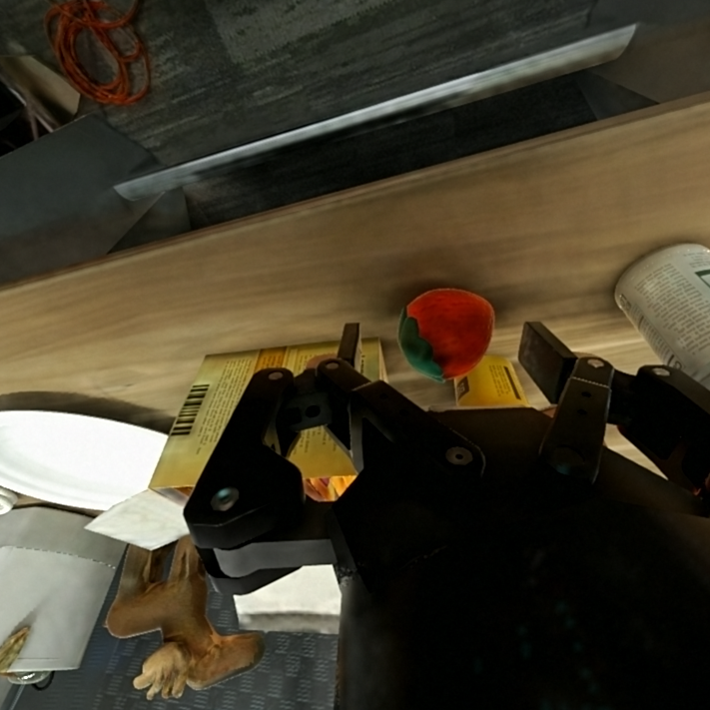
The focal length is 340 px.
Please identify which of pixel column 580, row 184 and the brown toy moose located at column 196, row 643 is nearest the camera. Pixel column 580, row 184.
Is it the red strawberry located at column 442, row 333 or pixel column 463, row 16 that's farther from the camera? Pixel column 463, row 16.
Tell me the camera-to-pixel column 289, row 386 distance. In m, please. 0.113 m.
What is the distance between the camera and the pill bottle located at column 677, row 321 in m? 0.128 m.
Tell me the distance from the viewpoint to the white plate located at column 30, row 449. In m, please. 0.332 m.
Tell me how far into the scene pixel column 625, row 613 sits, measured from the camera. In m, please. 0.032 m.
